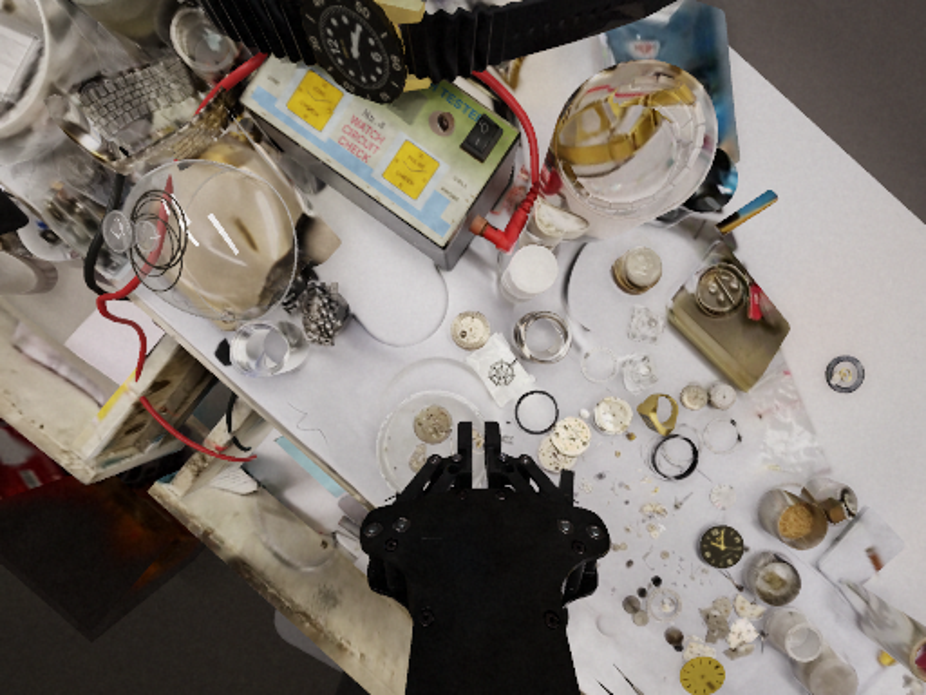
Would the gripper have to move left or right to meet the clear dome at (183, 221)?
Left.
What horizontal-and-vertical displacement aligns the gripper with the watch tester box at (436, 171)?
Left by 0.023 m, up by 0.132 m.
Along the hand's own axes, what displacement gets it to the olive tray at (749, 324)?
Right by 0.181 m, up by 0.043 m, forward by 0.057 m.
